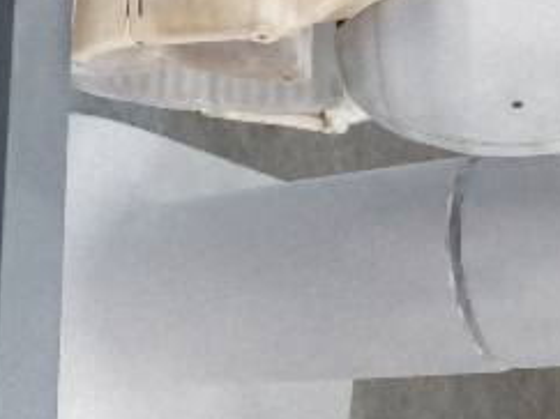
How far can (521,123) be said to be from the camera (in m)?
0.21

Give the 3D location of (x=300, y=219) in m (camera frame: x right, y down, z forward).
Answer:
(0.015, 0.007, 0.654)

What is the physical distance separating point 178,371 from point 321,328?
0.574ft

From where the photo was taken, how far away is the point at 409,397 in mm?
1803

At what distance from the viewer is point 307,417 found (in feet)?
3.43

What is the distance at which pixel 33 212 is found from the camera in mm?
220

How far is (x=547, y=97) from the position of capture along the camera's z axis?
20.0cm

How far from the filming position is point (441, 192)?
1.945ft

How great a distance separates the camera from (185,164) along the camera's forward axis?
935 mm

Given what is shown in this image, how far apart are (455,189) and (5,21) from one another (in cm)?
41.7

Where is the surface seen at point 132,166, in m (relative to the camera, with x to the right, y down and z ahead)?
(-0.149, -0.043, 0.874)

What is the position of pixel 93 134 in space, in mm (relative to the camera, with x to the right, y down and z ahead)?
(-185, -75, 857)

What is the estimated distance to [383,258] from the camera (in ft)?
1.97

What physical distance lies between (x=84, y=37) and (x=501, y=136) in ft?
0.37

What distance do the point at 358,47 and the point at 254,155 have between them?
1286mm

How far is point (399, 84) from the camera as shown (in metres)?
0.21
